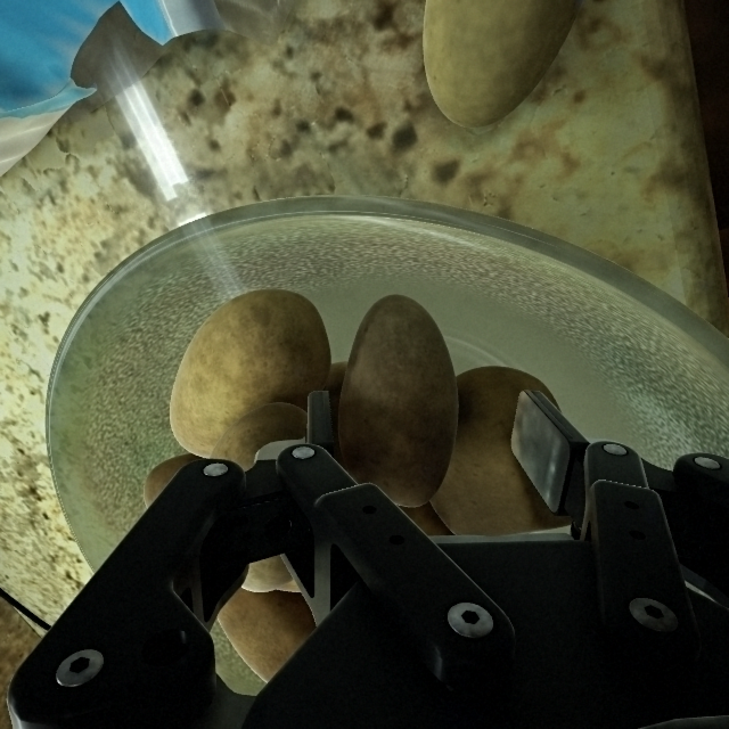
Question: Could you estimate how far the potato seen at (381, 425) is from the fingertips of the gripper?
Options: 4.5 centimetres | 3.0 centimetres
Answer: 3.0 centimetres

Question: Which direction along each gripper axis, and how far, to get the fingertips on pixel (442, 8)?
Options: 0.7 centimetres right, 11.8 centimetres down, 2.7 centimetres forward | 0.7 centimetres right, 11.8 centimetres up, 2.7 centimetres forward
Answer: 0.7 centimetres right, 11.8 centimetres up, 2.7 centimetres forward

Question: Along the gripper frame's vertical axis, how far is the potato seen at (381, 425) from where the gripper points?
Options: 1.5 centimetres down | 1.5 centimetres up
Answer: 1.5 centimetres down

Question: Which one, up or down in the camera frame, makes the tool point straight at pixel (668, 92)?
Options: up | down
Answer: up

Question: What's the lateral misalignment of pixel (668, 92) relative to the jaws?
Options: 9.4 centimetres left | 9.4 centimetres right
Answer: 9.4 centimetres right

